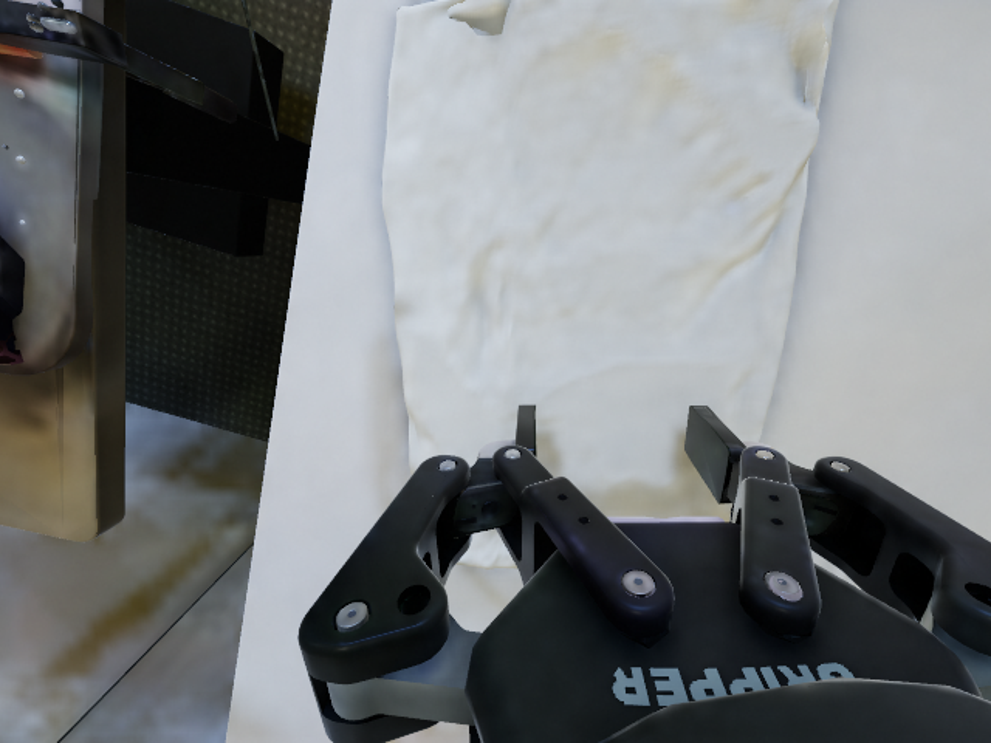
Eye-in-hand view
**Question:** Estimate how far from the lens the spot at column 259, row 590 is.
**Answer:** roughly 10.5 inches

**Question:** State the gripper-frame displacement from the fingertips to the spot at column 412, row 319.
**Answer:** 3.6 inches to the left, 1.5 inches up and 1.4 inches forward

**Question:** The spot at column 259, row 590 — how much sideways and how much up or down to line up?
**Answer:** 8.6 inches to the left and 5.9 inches down

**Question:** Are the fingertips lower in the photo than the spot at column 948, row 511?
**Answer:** no

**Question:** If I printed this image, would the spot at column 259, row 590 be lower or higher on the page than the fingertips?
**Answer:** lower

